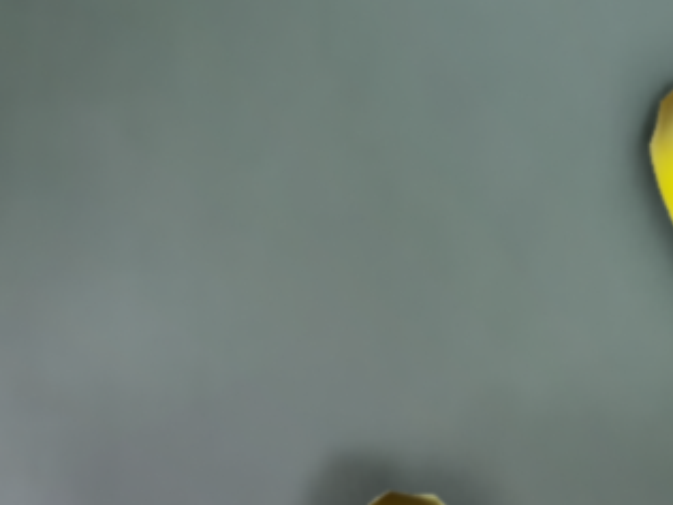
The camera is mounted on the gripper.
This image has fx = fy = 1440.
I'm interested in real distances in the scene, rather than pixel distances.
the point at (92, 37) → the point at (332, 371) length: 1.9 inches
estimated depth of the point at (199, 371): 6.6 inches
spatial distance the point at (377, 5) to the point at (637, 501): 2.8 inches
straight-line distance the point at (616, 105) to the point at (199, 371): 2.2 inches
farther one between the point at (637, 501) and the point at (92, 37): the point at (637, 501)
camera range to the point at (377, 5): 6.0 inches
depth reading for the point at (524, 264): 6.5 inches
